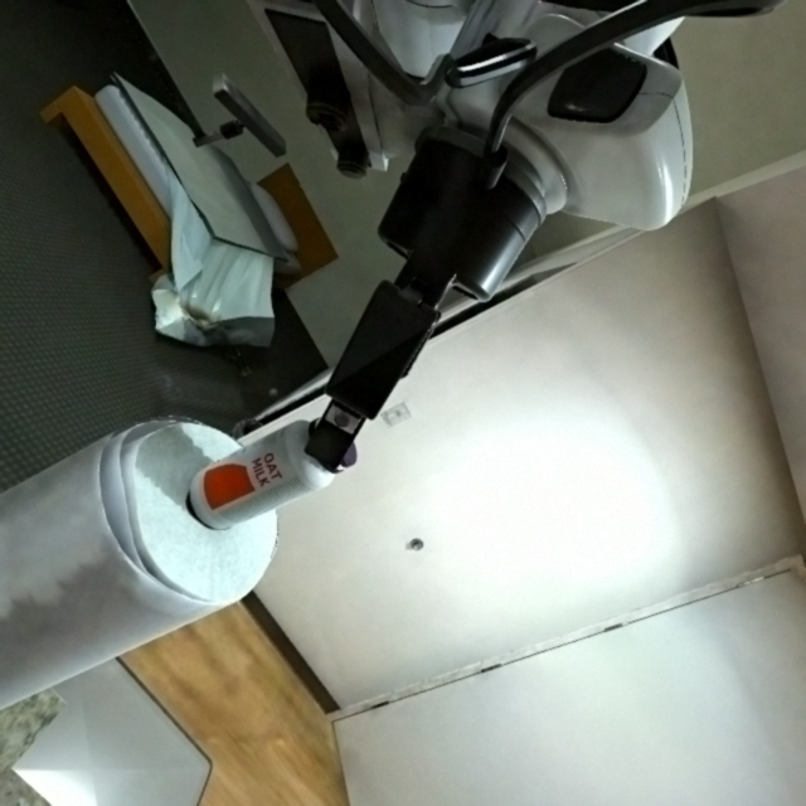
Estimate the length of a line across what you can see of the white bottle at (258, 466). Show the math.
True size ≈ 4.6 cm
Edges: (247, 444), (279, 507)
Apparent size = √((279 − 247)² + (507 − 444)²) = 71 px
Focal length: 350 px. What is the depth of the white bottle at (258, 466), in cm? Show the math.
Distance from the camera = focal length × true size / apparent size = 350 × 4.6 / 71 = 22.7 cm
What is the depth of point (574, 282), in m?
1.283
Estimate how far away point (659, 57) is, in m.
0.205
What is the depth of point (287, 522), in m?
1.619
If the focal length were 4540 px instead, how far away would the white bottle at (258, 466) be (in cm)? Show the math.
Distance from the camera = focal length × true size / apparent size = 4540 × 4.6 / 71 = 294.1 cm
